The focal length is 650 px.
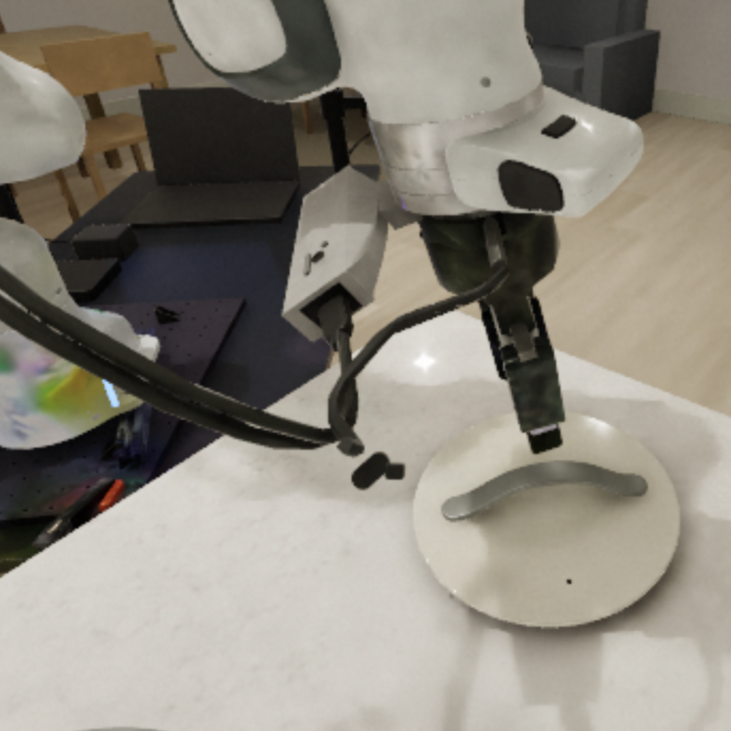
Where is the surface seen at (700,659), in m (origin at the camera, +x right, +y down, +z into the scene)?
(0.214, 0.186, 0.380)

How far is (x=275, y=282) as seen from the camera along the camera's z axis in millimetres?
1223

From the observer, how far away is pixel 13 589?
53.9 cm

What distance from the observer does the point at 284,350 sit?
1.04 metres

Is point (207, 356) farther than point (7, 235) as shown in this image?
Yes

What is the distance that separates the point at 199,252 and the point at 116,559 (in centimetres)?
90.6

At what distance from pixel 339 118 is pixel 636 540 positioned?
3.206ft

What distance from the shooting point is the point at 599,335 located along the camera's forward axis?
2.26 m

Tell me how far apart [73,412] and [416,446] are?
462mm

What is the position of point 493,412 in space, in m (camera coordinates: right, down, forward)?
(0.127, 0.041, 0.599)

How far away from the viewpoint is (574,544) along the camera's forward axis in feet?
1.47

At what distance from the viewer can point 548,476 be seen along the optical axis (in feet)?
1.52

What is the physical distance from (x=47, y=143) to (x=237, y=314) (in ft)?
1.42

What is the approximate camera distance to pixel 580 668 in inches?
15.57

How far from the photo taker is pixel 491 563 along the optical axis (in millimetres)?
451
